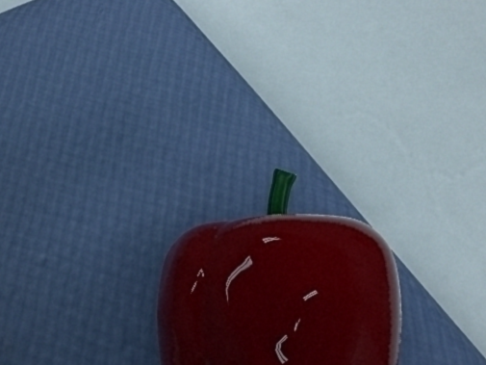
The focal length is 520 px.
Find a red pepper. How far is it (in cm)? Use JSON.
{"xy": [299, 310], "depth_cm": 13.4}
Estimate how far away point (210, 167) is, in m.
0.232
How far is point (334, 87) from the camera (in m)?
0.305
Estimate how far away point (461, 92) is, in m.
0.303
